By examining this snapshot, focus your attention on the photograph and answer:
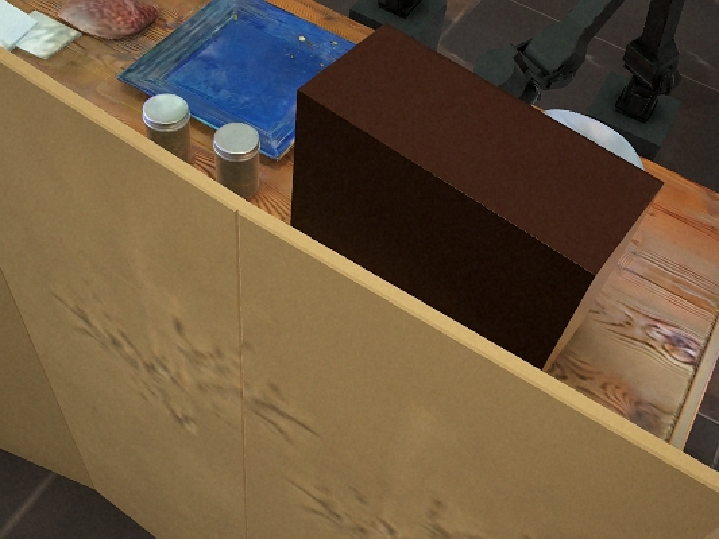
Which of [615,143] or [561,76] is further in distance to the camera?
[615,143]

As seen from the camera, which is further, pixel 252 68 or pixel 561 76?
pixel 252 68

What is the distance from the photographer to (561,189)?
89.9 centimetres

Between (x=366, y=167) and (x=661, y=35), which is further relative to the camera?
(x=661, y=35)

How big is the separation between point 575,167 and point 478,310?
208 millimetres

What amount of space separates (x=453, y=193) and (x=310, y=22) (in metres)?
0.689

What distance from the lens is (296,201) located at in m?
1.102

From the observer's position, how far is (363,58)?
3.260 ft

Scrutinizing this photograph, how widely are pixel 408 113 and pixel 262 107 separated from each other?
455 mm

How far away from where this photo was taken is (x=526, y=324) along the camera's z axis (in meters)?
0.953

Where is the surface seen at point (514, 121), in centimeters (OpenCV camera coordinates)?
(18.2, -17.3, 95.5)

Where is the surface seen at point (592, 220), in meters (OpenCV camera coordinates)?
(0.252, -0.053, 0.876)

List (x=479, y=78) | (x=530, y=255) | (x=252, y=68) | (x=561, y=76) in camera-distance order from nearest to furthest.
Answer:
(x=530, y=255)
(x=479, y=78)
(x=561, y=76)
(x=252, y=68)

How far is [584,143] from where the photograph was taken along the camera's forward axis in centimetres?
94.6

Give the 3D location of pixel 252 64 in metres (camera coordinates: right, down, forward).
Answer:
(-0.181, -0.349, 1.396)

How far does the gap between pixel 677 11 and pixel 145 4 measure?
2.918 ft

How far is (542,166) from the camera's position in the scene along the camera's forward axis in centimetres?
91.7

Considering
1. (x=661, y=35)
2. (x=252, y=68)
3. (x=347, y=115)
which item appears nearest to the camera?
(x=347, y=115)

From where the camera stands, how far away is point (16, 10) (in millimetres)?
1414

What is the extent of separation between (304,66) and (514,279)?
0.663m

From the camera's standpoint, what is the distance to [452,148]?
91.8 cm

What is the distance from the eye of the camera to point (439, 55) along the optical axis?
1012 millimetres

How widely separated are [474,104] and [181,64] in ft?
2.012
